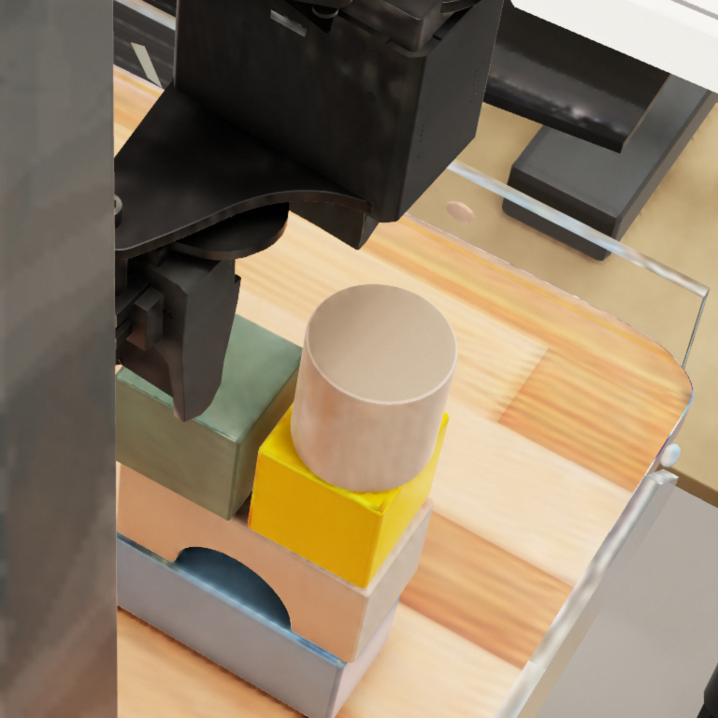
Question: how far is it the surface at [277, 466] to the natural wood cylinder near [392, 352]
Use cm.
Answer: 3.8

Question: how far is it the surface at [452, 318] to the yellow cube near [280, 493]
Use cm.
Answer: 14.4

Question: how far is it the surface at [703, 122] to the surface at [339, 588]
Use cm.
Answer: 74.1

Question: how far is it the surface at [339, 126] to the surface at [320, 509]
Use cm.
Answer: 10.4

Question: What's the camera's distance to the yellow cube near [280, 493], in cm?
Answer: 44.5

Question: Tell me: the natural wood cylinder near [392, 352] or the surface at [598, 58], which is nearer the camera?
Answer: natural wood cylinder near [392, 352]

